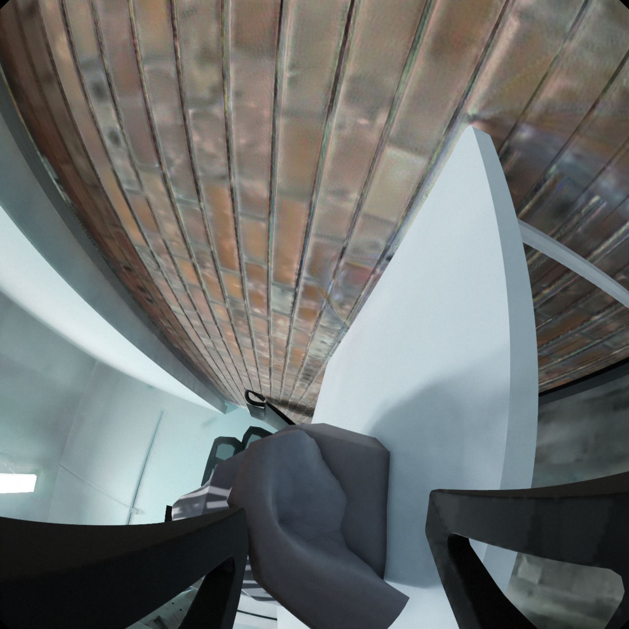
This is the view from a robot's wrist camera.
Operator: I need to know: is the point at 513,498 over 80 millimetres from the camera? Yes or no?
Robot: no
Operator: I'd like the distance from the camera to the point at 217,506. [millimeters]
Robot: 149 millimetres
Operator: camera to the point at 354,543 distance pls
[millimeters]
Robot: 148 millimetres
